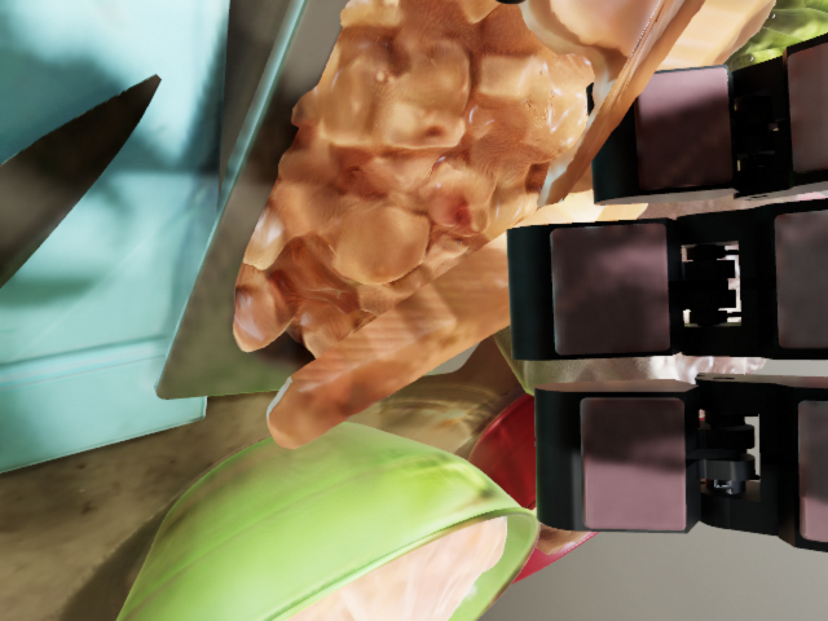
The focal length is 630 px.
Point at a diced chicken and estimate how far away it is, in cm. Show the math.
Pixel: (412, 80)
Endpoints: (397, 36), (427, 151)
Size in pixels = √((427 - 397)² + (151 - 36)²) = 119 px
True size ≈ 3.5 cm
Distance from the camera = focal length × true size / size in pixels = 630 × 3.5 / 119 = 18.5 cm
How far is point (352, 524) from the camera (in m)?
0.33
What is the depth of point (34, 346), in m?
0.27
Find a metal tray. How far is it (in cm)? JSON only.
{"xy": [210, 356], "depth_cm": 25.7}
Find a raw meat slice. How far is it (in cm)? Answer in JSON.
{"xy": [639, 32], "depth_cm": 12.0}
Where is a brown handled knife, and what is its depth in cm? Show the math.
Pixel: (82, 145)
Endpoints: (33, 142), (88, 190)
Size in pixels = √((88 - 33)² + (190 - 142)²) = 73 px
True size ≈ 2.4 cm
Distance from the camera = focal length × true size / size in pixels = 630 × 2.4 / 73 = 20.7 cm
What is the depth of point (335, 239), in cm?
21.9
